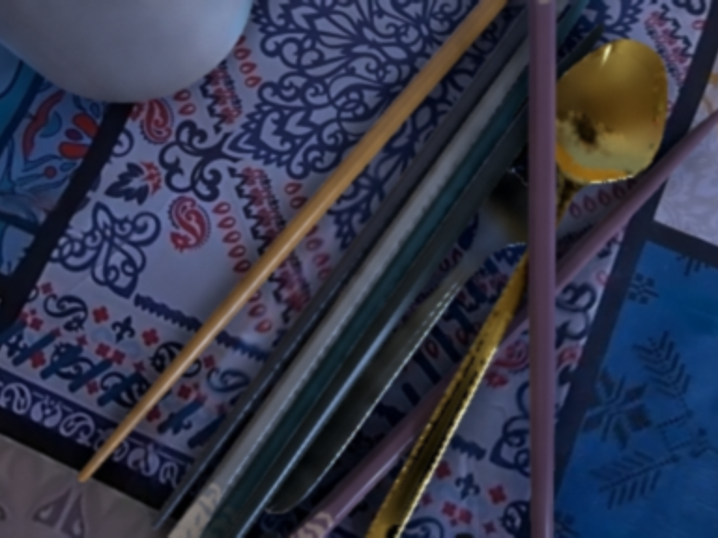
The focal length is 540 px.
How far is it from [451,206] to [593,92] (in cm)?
5.8

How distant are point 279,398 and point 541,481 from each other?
0.077 metres

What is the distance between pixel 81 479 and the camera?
162 millimetres

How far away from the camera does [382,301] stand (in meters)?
0.163

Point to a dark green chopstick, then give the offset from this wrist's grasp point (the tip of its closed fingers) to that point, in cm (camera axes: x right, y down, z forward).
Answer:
(509,150), offset (4.6, -9.2, 6.6)

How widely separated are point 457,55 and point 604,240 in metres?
0.079

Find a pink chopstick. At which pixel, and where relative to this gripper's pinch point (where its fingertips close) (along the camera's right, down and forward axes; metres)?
(539, 150), offset (0.049, -0.088, 0.048)

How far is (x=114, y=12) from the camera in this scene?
0.144 metres

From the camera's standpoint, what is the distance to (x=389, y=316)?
0.520ft

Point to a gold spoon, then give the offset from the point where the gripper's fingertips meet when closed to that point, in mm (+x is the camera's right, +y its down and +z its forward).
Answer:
[606,114], offset (78, -104, 67)

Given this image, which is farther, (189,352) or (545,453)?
(189,352)

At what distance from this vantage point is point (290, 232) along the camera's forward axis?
0.562 feet

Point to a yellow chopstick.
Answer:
[373,135]

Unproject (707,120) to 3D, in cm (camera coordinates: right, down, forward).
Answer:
(11.6, -4.9, 17.2)

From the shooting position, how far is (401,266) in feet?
0.539

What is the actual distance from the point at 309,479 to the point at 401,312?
5.6cm

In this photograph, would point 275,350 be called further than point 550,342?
Yes

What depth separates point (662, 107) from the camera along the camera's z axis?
16.0 centimetres

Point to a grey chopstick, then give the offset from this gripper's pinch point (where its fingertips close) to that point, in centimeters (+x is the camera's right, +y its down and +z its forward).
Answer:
(399, 200), offset (1.1, -7.7, 7.1)

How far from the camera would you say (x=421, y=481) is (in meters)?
0.153

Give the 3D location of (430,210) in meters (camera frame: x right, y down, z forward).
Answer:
(0.023, -0.018, 0.167)

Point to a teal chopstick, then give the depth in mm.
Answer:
[346,344], 161 mm
